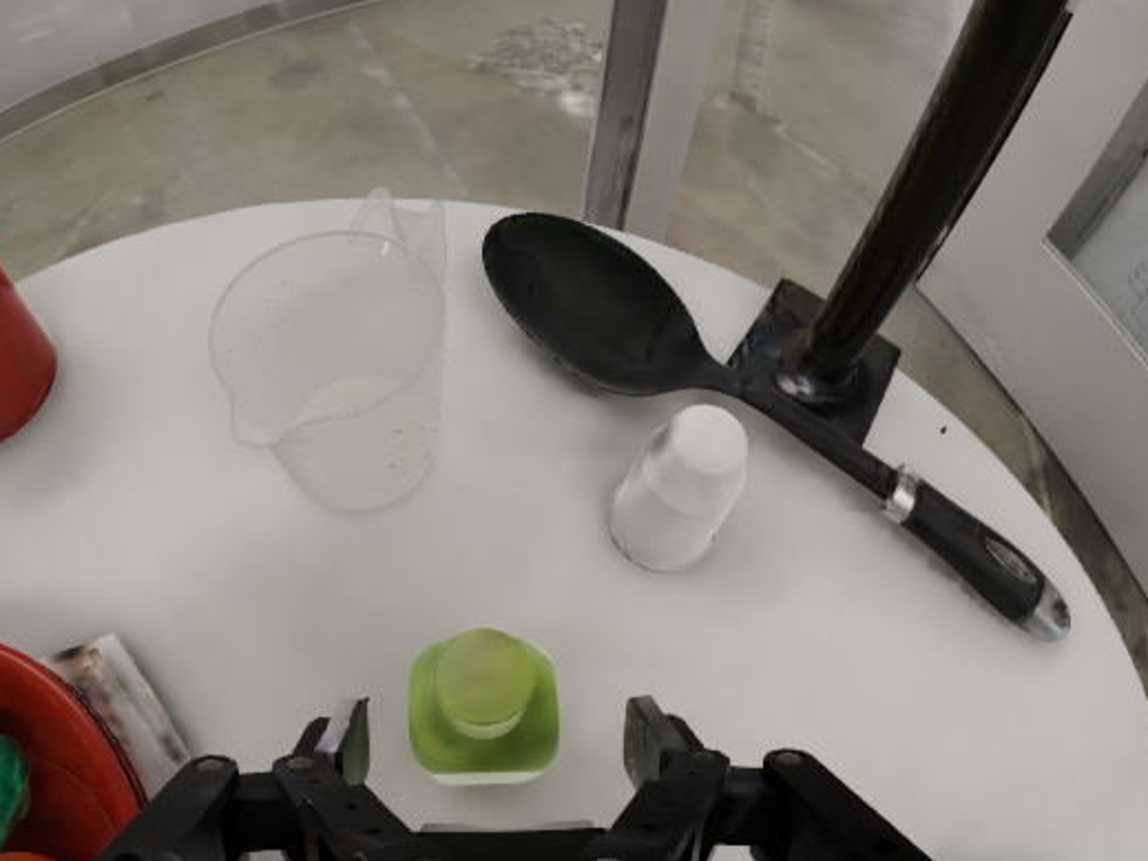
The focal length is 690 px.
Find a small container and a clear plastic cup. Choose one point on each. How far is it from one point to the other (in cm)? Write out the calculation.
Small container: at (700, 445), depth ≈ 21.6 cm
Clear plastic cup: at (341, 401), depth ≈ 30.8 cm
Gap in the image plane ≈ 13.4 cm
Depth gap = 30.8 - 21.6 = 9.2 cm
Distance = √(gap in the image plane² + depth gap²) = √(13.4² + 9.2²) = 16.3 cm
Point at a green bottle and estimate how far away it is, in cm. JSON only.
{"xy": [509, 738], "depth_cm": 15.7}
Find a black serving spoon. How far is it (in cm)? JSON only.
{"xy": [578, 324], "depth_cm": 32.3}
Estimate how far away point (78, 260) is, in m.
0.36
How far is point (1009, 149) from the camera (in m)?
0.94
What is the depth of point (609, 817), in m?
0.22
